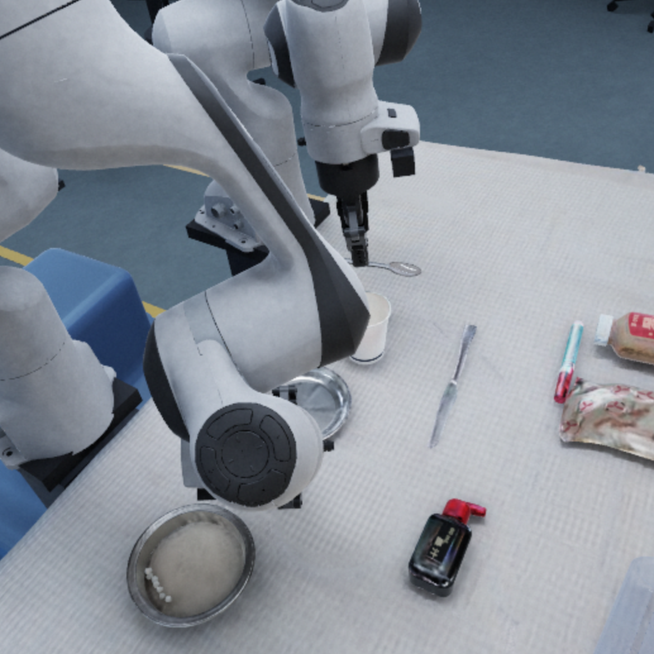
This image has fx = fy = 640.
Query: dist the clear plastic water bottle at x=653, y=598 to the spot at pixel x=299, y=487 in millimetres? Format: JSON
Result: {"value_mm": 363}
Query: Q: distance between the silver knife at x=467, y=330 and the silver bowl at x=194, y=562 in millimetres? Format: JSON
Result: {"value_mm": 488}
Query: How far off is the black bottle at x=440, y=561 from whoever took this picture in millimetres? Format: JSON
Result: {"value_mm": 657}
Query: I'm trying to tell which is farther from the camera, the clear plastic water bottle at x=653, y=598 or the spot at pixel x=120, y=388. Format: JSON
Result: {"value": "spot at pixel x=120, y=388"}
